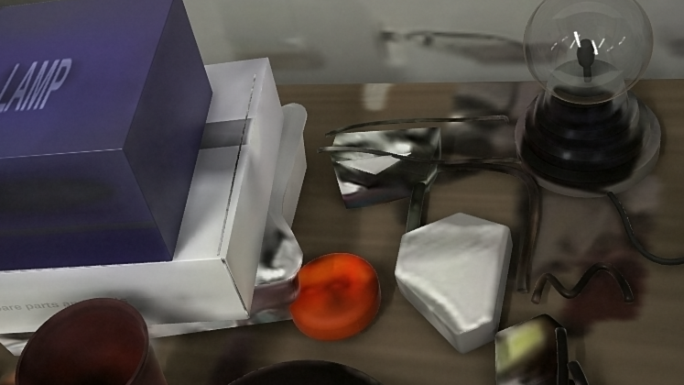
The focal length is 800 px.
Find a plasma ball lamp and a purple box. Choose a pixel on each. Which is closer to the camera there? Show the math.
Plasma ball lamp: at (605, 119), depth ≈ 64.7 cm
Purple box: at (87, 168), depth ≈ 48.4 cm
Compare the depths: 48.4 < 64.7
Closer to the camera: purple box
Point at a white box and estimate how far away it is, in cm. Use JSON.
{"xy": [233, 218], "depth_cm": 54.9}
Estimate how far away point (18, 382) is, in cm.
50.4
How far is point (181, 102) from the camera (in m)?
0.581
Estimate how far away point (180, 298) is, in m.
0.559
